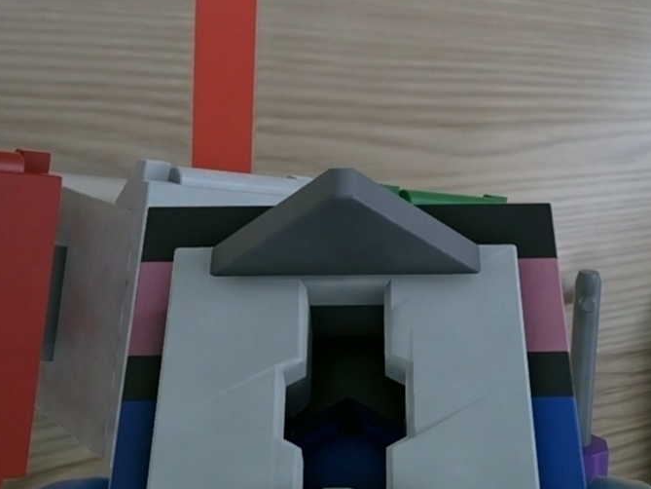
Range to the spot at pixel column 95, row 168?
about 304 mm
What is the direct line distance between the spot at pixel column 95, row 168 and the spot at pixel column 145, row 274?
about 195 mm
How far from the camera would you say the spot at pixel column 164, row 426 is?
about 94 mm
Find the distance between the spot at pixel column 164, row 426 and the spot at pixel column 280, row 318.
about 14 mm
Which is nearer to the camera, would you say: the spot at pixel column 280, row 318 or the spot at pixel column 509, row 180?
the spot at pixel column 280, row 318
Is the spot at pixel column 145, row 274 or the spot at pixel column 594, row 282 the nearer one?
the spot at pixel column 145, row 274
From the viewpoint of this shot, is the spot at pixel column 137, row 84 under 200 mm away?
no
